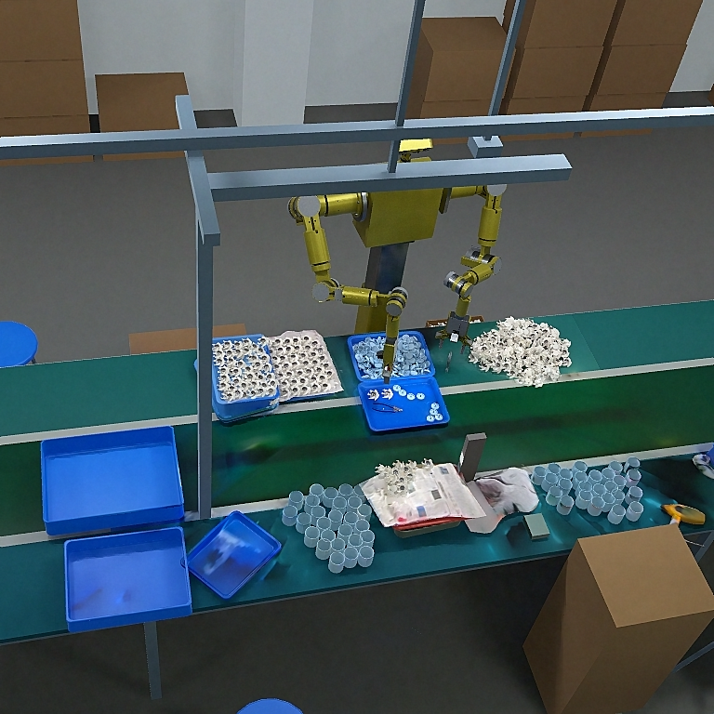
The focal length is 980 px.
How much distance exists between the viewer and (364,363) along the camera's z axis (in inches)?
160.31

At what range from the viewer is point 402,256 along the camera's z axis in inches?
162.16

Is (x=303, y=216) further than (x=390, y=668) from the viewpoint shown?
No

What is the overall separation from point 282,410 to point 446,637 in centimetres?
119.9

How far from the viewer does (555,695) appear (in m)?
3.860

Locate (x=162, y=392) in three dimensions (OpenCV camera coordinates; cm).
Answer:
(-77.1, 14.2, 389.6)

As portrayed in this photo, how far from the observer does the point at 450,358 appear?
419.2cm

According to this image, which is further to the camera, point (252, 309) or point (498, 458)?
point (252, 309)

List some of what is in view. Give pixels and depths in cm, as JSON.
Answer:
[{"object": "white sheet", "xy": [337, 384], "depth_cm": 399.0}, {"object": "blue tray", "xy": [403, 418], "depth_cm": 394.1}, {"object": "white fan rotors", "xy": [260, 377], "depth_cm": 391.3}]

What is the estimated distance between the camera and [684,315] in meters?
4.554

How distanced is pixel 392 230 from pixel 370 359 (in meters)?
0.539

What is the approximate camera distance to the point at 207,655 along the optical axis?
3959 mm

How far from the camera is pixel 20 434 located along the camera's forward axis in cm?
368.2

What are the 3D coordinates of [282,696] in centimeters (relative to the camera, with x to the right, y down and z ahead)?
(-29.5, 134.0, 388.0)

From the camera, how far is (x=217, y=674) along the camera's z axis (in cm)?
391.1

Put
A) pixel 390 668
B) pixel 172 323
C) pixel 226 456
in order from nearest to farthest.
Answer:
1. pixel 226 456
2. pixel 390 668
3. pixel 172 323

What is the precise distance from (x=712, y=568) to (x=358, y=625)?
1.679m

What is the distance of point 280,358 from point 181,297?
145.8 cm
